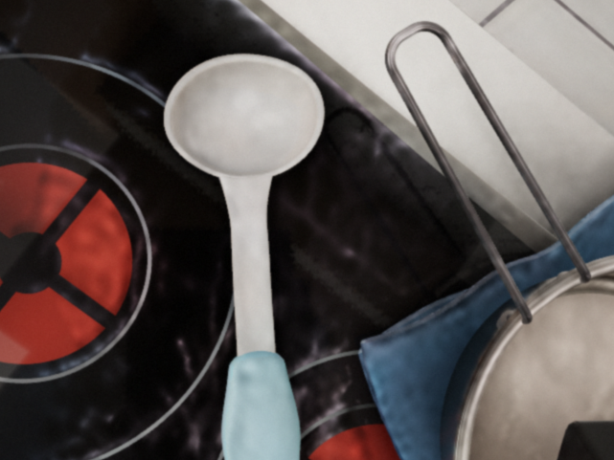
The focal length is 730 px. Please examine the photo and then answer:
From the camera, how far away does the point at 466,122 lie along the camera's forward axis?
8.15 inches

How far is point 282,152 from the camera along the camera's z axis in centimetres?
19.2

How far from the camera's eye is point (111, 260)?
0.620 feet

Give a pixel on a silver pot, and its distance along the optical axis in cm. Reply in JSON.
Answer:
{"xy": [506, 409], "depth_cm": 19.4}

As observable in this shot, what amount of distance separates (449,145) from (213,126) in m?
0.067

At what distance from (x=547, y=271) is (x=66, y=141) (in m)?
0.133

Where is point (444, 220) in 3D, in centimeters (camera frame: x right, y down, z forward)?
(3.8, -0.3, 20.1)

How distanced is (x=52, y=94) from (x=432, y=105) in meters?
0.103

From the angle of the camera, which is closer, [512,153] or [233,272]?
[512,153]

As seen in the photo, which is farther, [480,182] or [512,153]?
[480,182]

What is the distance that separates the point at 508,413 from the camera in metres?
0.194

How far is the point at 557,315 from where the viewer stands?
0.197 metres

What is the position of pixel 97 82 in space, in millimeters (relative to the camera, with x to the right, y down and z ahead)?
(-55, -38, 190)

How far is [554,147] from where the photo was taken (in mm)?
210

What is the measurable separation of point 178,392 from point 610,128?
0.471 ft

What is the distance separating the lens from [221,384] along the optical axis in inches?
7.55

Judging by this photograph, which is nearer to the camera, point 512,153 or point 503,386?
point 512,153

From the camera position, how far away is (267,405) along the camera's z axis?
186mm
